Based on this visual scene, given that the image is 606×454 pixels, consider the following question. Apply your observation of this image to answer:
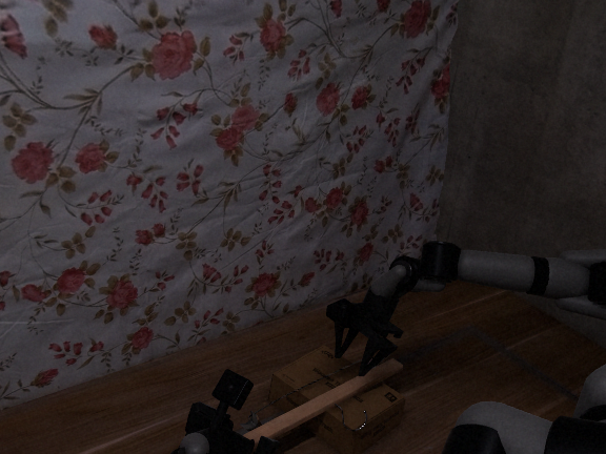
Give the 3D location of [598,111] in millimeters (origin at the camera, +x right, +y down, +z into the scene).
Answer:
(641, -250, 1516)

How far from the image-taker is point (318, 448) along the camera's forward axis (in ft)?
4.053

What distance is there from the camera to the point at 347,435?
3.937 feet

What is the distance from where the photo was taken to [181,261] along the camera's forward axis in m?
1.362

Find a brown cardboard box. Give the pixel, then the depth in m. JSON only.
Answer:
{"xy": [384, 399], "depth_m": 1.269}

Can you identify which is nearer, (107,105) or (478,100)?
(107,105)

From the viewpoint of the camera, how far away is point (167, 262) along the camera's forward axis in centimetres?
133.9

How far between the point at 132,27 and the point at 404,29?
2.107 feet

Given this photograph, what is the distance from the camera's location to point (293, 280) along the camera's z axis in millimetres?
1588

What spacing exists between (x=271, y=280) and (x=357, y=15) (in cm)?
58.6

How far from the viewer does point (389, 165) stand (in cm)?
164.9

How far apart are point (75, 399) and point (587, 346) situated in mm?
1113

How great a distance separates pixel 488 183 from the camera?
70.62 inches

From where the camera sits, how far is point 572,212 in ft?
5.274

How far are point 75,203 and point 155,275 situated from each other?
235mm

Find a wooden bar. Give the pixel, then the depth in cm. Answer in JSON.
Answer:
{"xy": [303, 410], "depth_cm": 119.9}

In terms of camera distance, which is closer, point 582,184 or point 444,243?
point 444,243

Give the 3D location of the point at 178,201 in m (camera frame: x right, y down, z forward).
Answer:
(-0.230, -0.048, 1.299)

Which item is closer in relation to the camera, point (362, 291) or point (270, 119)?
point (270, 119)
